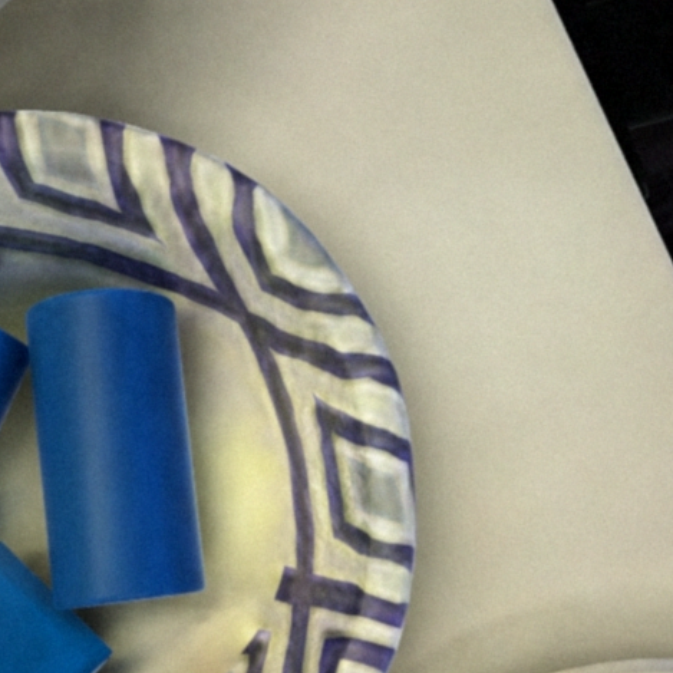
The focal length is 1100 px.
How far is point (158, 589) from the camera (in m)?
0.208
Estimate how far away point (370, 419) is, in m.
0.207
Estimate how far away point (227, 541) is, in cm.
23.8
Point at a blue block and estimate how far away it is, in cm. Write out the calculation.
Position in the image: (114, 396)
Opposite edges: (96, 289), (130, 600)
Span in pixels = √((130 - 96)² + (600 - 289)²) = 313 px
Physical span ≈ 6.0 cm
Depth = focal length · physical span / span in pixels = 1100 · 6.0 / 313 = 21.1 cm
